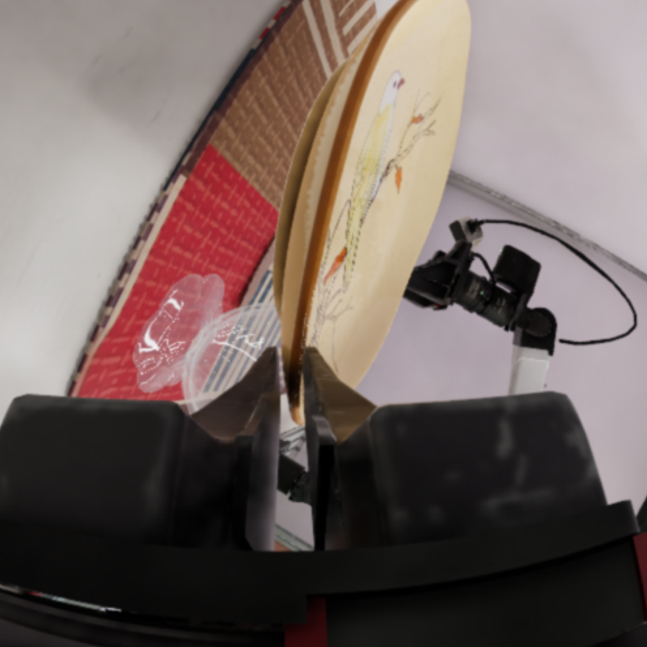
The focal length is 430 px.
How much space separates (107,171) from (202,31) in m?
0.083

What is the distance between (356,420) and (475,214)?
1096 millimetres

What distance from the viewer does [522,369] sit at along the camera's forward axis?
0.626m

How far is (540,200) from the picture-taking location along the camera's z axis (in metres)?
0.936

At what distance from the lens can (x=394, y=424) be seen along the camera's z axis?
3.4 cm

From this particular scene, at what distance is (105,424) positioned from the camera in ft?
0.107

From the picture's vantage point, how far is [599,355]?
3.103 feet

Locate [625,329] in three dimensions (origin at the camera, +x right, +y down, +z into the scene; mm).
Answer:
(789, 22, 938)

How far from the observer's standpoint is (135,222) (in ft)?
0.666

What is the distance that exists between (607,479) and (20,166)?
4.051ft

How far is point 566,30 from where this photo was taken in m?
0.447

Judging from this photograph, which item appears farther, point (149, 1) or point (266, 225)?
point (266, 225)

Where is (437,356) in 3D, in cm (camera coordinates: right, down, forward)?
(27.9, 8.2, 102.7)

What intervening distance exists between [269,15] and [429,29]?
10.8 cm

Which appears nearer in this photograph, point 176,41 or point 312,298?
point 312,298

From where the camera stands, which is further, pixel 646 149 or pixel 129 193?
pixel 646 149

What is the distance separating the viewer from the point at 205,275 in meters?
0.288
